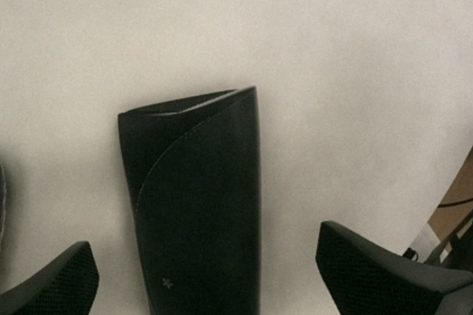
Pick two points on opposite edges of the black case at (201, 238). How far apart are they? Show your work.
True size ~ 6.1 cm
Opposite edges: (137, 245), (262, 233)
Size in pixels = sqrt((262 - 137)**2 + (245 - 233)**2) = 126 px
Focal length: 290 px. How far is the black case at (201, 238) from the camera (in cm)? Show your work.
Depth = focal length * true size / size in pixels = 290 * 6.1 / 126 = 14.0 cm
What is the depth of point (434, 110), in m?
0.148
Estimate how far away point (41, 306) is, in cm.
7.4
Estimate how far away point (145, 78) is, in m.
0.147
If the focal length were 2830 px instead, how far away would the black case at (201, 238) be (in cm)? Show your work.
Depth = focal length * true size / size in pixels = 2830 * 6.1 / 126 = 137.0 cm
